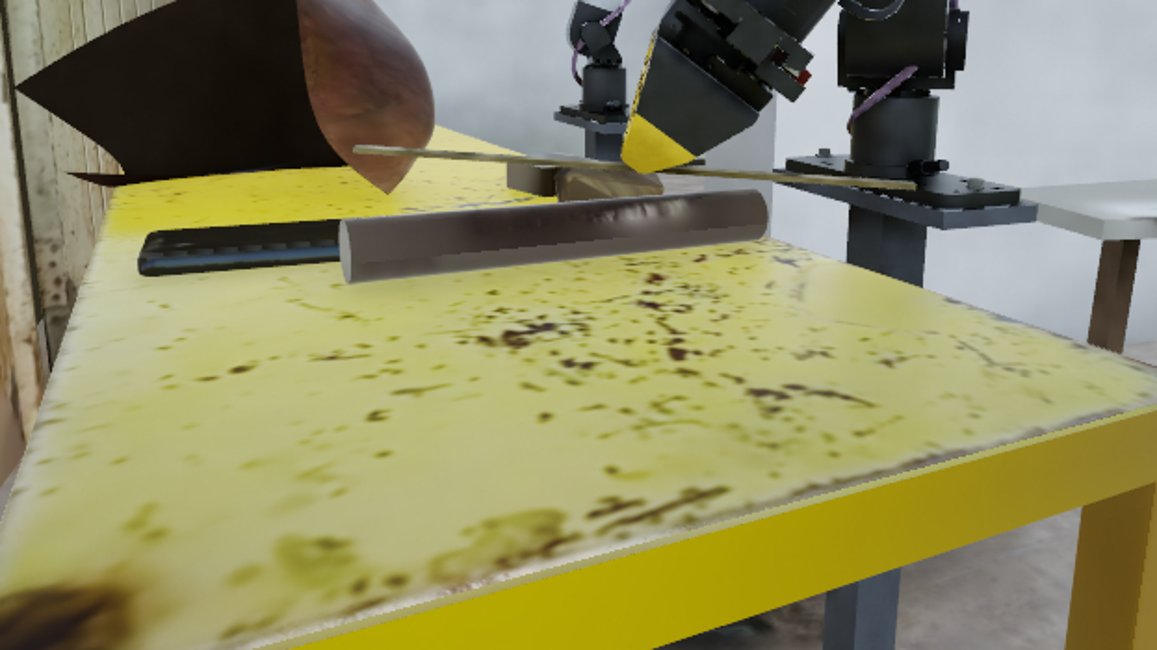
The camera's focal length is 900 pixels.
- The metal pipe width? Answer in centimeters.
= 2.9
